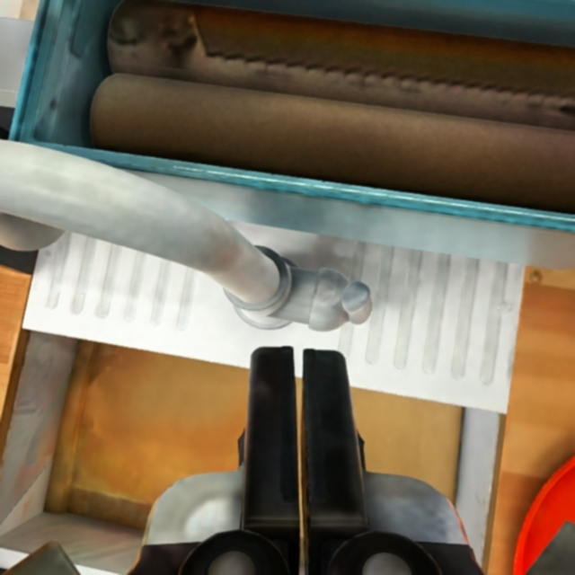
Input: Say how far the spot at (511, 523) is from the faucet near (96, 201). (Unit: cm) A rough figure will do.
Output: 31
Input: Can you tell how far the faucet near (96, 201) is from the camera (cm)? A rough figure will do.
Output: 14
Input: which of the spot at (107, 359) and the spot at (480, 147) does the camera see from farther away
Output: spot at (107, 359)
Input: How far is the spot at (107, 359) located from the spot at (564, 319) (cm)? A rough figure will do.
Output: 35
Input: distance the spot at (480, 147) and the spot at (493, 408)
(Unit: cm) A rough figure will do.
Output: 19
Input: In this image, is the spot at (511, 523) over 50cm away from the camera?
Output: No
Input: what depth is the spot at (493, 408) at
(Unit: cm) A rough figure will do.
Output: 33
